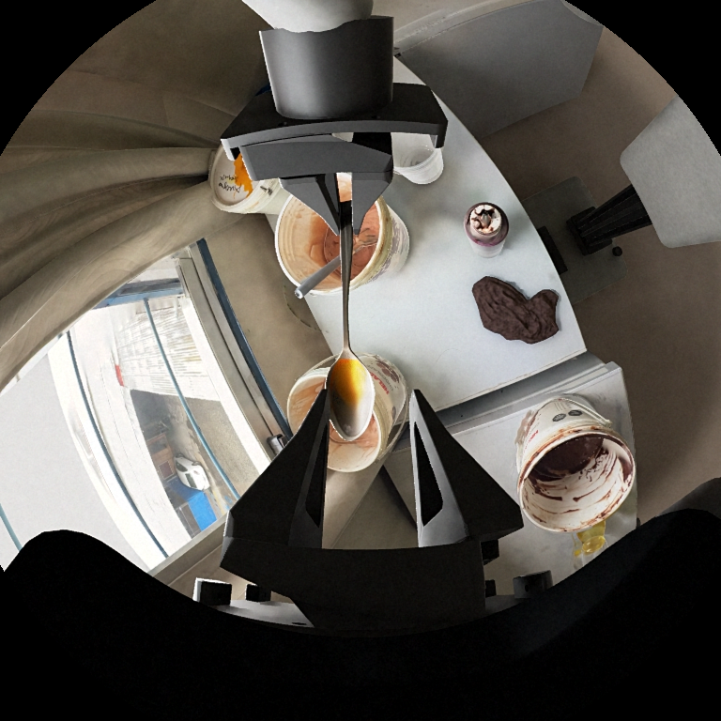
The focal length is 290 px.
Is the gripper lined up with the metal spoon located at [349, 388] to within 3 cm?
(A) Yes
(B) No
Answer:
B
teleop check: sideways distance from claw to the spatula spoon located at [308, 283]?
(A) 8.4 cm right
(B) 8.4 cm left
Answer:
B
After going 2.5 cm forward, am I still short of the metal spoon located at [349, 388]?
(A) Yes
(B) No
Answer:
A
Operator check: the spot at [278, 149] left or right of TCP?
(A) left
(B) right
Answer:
A
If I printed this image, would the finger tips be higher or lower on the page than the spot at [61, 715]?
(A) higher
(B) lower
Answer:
A
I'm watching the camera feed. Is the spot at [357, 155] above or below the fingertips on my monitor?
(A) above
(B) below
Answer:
A
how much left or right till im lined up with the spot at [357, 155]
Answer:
0.6 cm left
